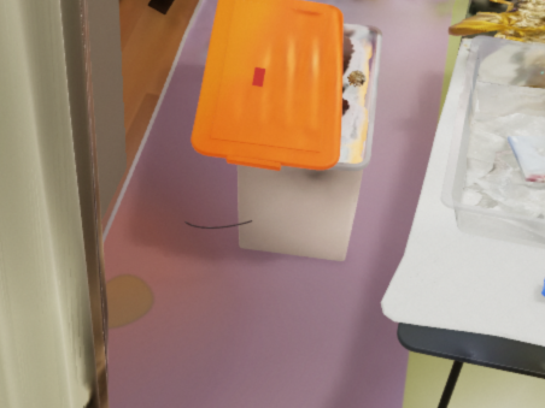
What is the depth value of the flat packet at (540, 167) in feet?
9.9
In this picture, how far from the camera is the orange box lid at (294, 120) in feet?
10.5
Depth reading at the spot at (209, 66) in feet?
10.9
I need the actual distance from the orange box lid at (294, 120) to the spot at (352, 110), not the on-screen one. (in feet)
0.5
